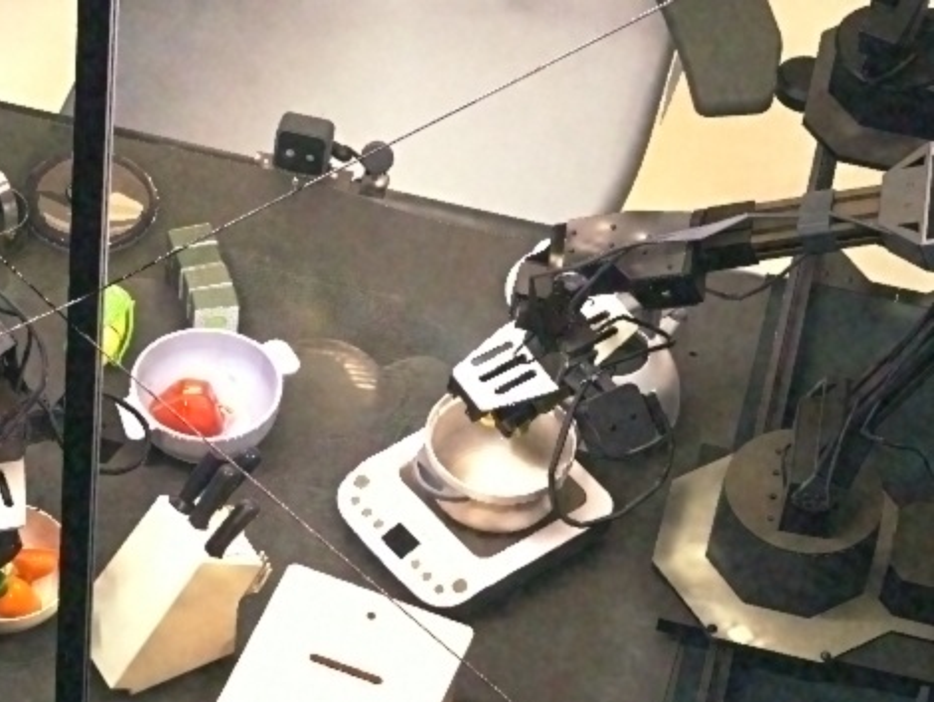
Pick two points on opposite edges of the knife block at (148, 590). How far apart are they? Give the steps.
Actual span ≈ 10.9 cm
Opposite edges: (99, 574), (236, 620)
Span in the image = √((236 - 99)² + (620 - 574)²) = 145 px
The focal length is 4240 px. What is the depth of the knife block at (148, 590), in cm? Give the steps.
Distance from the camera = focal length · actual span / span in the image = 4240 · 10.9 / 145 = 318.7 cm
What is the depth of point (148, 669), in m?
3.20
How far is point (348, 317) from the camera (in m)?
3.48
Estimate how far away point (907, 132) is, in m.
3.61
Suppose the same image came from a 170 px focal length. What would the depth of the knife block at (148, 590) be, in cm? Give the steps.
Distance from the camera = focal length · actual span / span in the image = 170 · 10.9 / 145 = 12.8 cm
